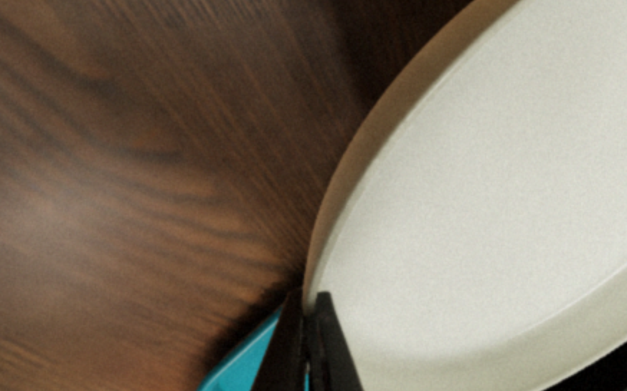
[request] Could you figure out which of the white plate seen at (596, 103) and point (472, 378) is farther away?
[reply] point (472, 378)
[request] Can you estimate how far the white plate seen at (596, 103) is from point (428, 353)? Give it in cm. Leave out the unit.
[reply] 11.1
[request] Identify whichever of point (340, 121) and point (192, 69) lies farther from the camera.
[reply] point (340, 121)
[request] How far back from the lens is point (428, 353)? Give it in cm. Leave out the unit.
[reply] 17.4
